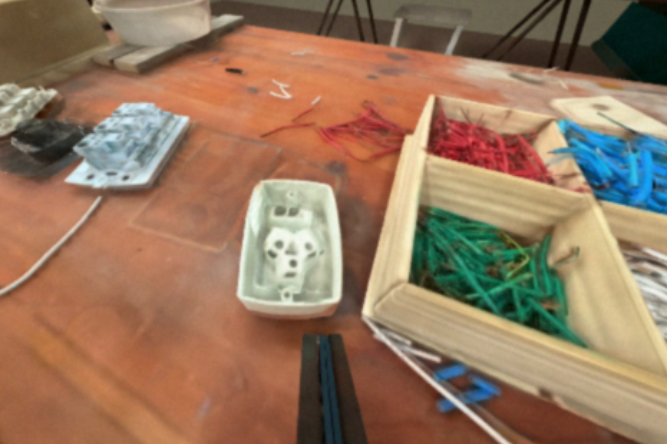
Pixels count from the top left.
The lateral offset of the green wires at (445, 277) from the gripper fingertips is 3.0 in to the right.
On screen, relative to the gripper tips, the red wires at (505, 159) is higher.
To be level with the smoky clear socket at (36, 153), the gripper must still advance 4.6 in.
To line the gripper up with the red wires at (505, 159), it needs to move 5.1 in to the right.
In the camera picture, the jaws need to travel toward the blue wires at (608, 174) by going up.
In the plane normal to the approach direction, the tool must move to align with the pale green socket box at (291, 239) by 0.6 in to the left and 1.6 in up.
